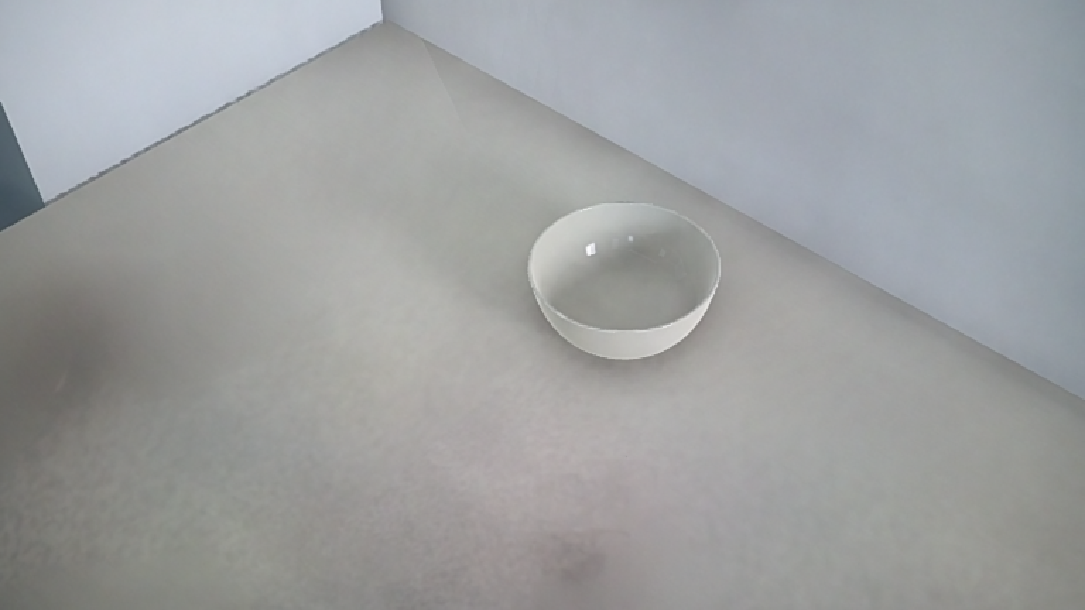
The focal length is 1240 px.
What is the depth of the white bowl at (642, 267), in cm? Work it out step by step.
Real size ≈ 12.0 cm
Opposite edges: (530, 279), (719, 279)
Size in the image = 719 - 530 = 189 px
Depth = focal length * real size / size in the image = 1240 * 12.0 / 189 = 78.7 cm
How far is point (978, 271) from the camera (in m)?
0.770
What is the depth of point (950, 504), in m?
0.709
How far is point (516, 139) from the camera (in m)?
0.969
